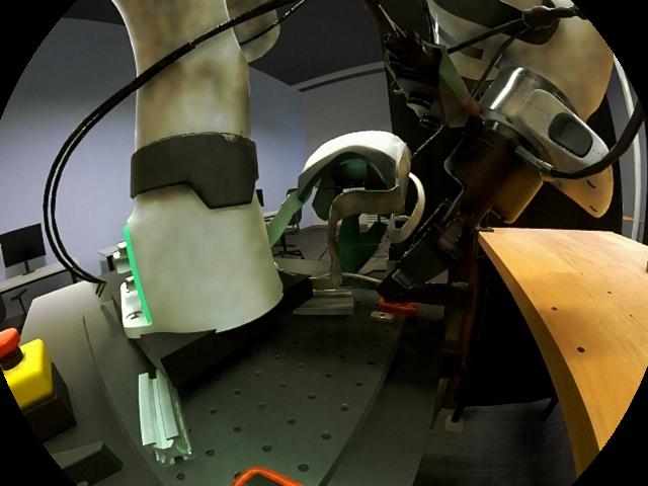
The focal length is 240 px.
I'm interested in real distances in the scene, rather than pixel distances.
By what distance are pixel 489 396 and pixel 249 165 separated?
1257mm

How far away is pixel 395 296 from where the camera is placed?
216mm

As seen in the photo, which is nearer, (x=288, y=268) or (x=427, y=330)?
(x=427, y=330)

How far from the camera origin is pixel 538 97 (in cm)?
8.6

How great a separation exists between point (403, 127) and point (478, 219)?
0.67 meters

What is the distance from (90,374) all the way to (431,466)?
106.8cm

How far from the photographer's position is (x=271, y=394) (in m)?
0.15

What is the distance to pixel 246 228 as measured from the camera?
0.18 m

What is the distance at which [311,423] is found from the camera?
0.12 m

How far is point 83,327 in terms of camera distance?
228 mm

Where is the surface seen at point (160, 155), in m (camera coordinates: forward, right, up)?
(0.128, -0.111, 0.060)

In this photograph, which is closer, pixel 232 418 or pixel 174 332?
pixel 232 418

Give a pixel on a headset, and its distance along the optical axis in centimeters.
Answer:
[359,167], 32.4 centimeters

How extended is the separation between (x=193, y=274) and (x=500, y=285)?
0.90 m

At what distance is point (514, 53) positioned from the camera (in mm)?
94

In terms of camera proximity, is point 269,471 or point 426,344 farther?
point 426,344

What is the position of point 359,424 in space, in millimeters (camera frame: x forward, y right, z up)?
(121, 23, -117)

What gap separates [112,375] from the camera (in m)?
0.14
